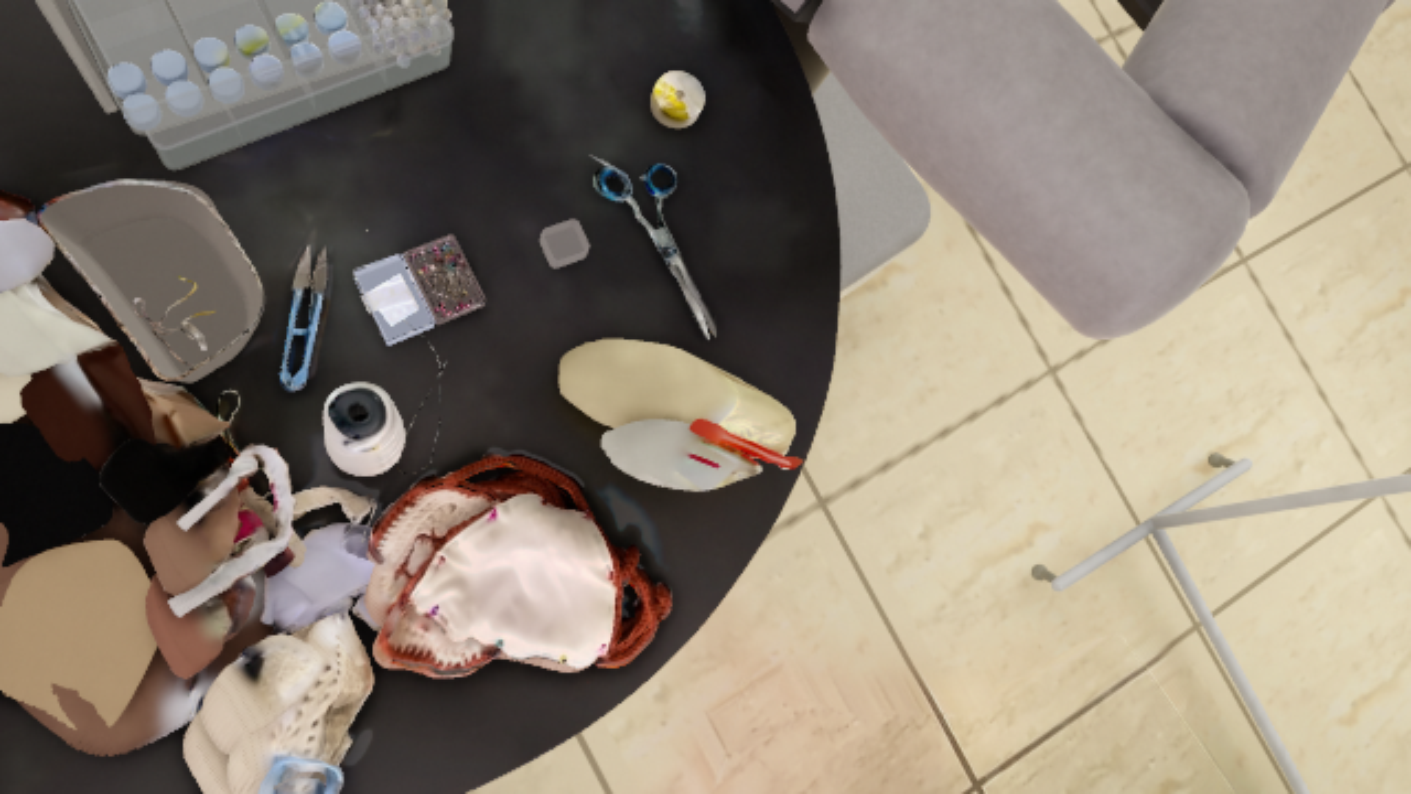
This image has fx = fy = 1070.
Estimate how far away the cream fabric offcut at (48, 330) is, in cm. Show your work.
Actual span ≈ 5.5 cm
Edge pixels: (29, 282), (61, 363)
Apparent span = √((61 - 29)² + (363 - 282)²) = 87 px
Depth = focal length · actual span / apparent span = 1070 · 5.5 / 87 = 67.6 cm
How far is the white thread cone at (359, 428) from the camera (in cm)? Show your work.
Actual span ≈ 5.0 cm
Edge pixels: (324, 428), (403, 428)
Apparent span = 403 - 324 = 79 px
Depth = focal length · actual span / apparent span = 1070 · 5.0 / 79 = 67.7 cm
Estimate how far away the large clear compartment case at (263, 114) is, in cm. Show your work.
Actual span ≈ 21.1 cm
Edge pixels: (159, 155), (451, 42)
Apparent span = √((451 - 159)² + (155 - 42)²) = 313 px
Depth = focal length · actual span / apparent span = 1070 · 21.1 / 313 = 72.1 cm
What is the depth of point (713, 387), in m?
0.75
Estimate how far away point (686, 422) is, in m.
0.73
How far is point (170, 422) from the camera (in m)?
0.66
